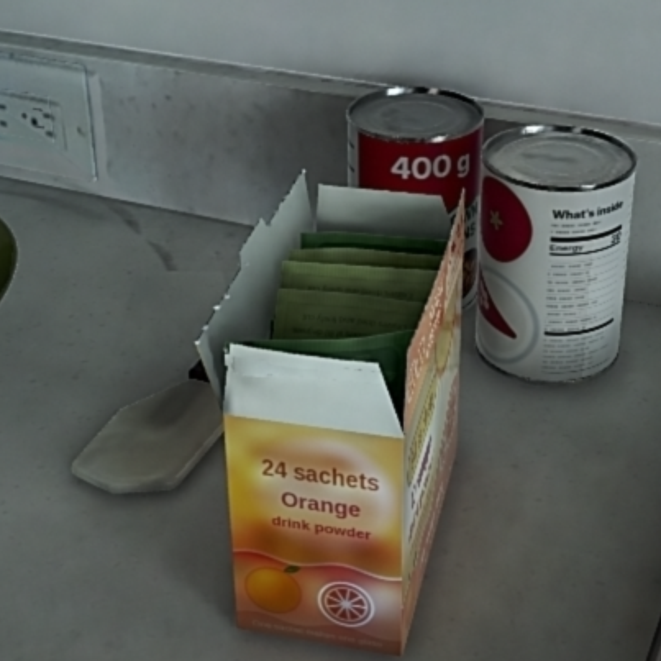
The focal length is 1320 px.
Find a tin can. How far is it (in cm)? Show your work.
Pixel: (548, 237)
Opposite edges: (551, 385), (560, 124)
Apparent size = √((560 - 551)² + (385 - 124)²) = 261 px
Actual size ≈ 13.5 cm
Distance from the camera = focal length · actual size / apparent size = 1320 · 13.5 / 261 = 68.3 cm
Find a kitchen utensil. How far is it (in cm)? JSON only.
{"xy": [146, 461], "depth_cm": 61.2}
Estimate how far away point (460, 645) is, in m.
0.513
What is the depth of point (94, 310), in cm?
74.9
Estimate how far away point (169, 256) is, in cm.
80.6
